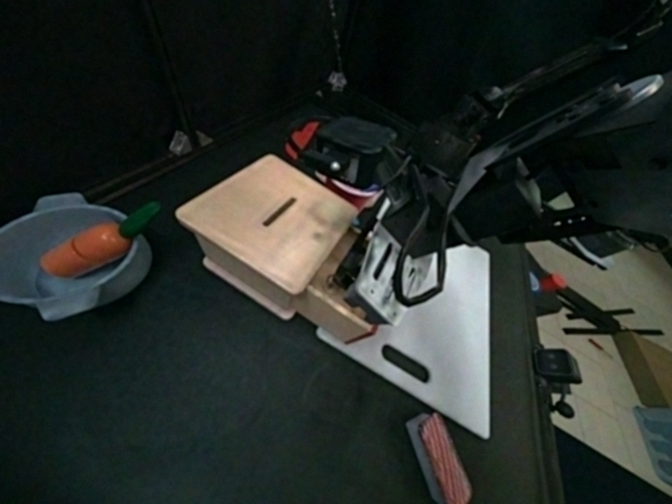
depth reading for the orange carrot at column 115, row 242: 22 centimetres
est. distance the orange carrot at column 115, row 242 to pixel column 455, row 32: 86 centimetres
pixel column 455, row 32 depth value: 53 centimetres
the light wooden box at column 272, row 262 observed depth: 20 centimetres
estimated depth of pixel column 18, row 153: 21 centimetres
